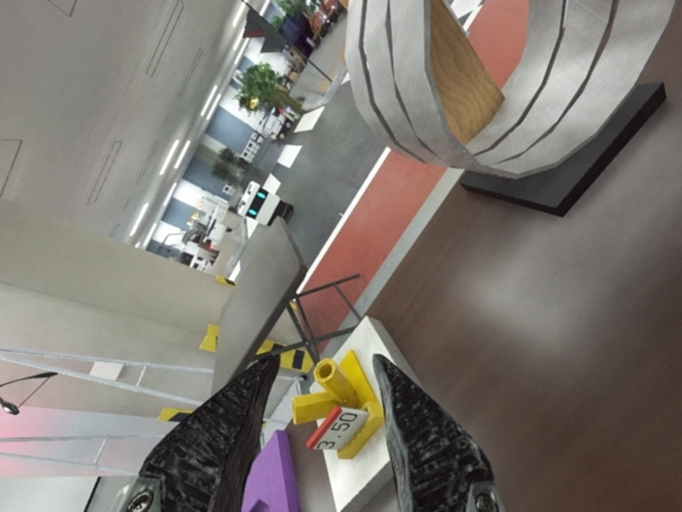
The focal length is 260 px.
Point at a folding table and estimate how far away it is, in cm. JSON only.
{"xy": [244, 336], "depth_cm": 115.0}
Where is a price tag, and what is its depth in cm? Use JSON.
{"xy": [329, 437], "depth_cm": 19.0}
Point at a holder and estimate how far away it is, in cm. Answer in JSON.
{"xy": [348, 388], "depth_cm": 21.2}
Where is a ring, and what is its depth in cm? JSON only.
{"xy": [530, 80], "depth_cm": 18.6}
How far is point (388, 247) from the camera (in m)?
1.777
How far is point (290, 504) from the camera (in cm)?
25.3
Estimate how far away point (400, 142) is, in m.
0.157
